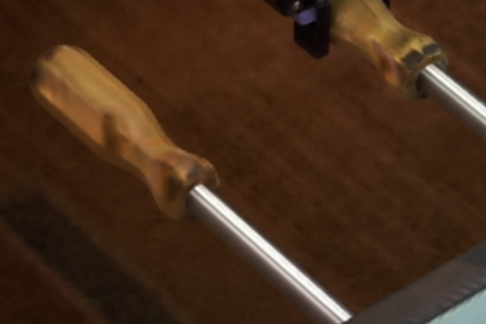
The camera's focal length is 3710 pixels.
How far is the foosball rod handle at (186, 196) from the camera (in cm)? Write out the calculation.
Real size ≈ 3.3 cm
Opposite edges: (169, 217), (212, 168)
Size in the image = √((212 - 169)² + (217 - 168)²) = 65 px
Distance from the camera = focal length · real size / size in the image = 3710 · 3.3 / 65 = 188.4 cm
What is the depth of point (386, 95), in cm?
310.3
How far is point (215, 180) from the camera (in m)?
1.844
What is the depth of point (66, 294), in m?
2.912
